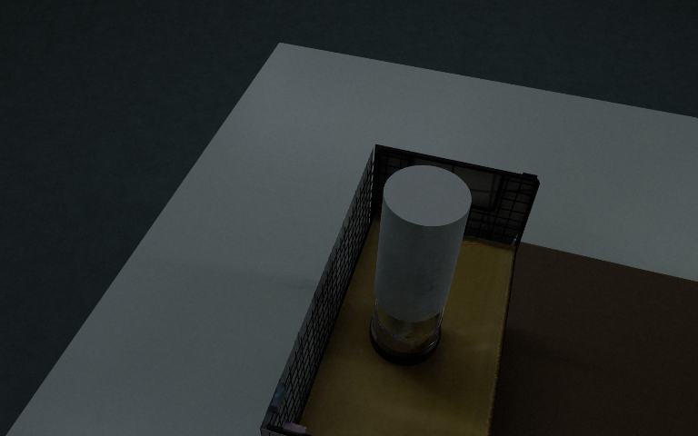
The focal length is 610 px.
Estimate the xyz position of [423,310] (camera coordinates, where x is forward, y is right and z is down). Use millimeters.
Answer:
(482, 59, 73)

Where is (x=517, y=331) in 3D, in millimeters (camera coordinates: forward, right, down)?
(753, 208, 140)

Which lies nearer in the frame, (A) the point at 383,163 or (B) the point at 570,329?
(A) the point at 383,163

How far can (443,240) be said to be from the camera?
0.423m

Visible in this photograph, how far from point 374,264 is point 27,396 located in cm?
123.8

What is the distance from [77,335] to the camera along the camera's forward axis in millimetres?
735

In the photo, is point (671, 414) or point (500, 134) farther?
point (500, 134)

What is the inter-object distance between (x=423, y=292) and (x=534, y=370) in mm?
324

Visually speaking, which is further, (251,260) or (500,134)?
(500,134)

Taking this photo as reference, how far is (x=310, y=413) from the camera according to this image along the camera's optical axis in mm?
509

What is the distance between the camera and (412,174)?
0.444 meters

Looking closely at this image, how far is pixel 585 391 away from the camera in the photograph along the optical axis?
27.53 inches

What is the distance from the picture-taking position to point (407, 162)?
0.614 meters

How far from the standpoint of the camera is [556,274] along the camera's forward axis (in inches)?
32.10

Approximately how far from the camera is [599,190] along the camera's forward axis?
93.2cm

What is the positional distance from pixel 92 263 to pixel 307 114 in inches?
40.59
